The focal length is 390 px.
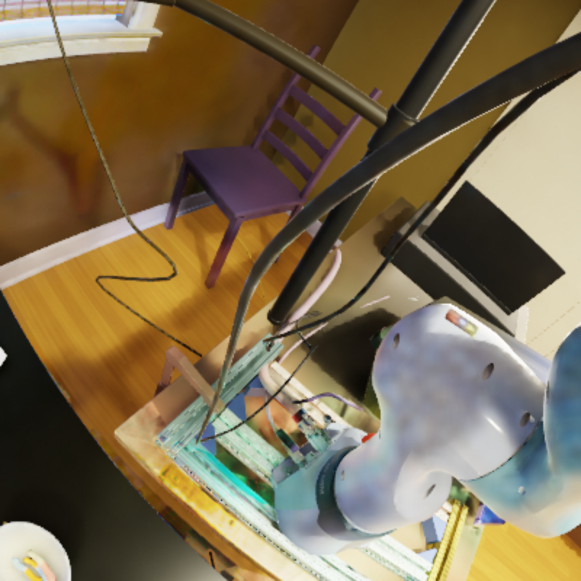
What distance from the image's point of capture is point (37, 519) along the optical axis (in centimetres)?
40.0

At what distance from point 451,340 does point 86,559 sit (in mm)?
530

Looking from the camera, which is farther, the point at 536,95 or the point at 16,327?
the point at 16,327

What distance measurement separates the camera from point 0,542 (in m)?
0.331

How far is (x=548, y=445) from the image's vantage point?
0.571ft

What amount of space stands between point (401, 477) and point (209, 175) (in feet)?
4.752

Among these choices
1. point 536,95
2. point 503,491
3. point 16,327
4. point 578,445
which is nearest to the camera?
point 536,95

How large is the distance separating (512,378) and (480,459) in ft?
0.210

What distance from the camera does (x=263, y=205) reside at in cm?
155.3

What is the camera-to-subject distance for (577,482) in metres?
0.158

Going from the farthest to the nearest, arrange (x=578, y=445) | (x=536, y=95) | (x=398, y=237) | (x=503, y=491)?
(x=398, y=237) > (x=503, y=491) > (x=578, y=445) > (x=536, y=95)

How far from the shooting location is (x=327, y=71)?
442mm

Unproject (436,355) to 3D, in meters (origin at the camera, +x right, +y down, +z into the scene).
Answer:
(0.102, 0.045, 0.259)

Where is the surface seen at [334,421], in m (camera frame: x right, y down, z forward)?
(0.072, 0.218, 0.626)

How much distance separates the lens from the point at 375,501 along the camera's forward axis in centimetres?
34.2

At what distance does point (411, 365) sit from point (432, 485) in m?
0.168

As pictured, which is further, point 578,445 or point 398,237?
point 398,237

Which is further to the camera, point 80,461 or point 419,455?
point 80,461

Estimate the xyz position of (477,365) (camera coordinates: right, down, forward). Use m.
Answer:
(0.130, 0.053, 0.251)

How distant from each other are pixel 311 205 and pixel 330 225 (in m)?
0.520

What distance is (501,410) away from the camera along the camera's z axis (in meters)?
0.241

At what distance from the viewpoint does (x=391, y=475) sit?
31.3cm

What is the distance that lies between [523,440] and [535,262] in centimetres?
75.8
